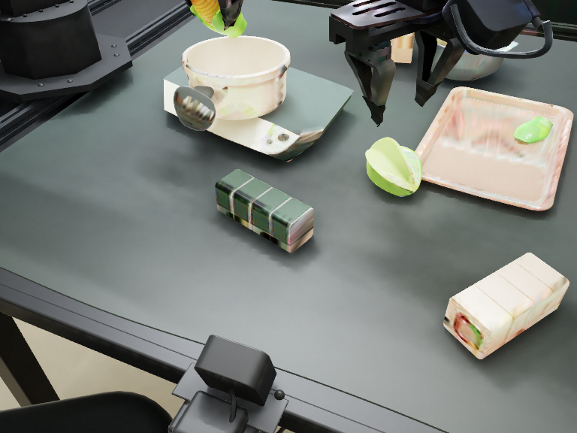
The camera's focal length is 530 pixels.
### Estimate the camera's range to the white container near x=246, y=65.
67.0 centimetres

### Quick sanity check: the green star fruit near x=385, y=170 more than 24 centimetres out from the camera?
yes

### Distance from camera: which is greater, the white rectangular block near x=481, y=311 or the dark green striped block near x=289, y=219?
the dark green striped block

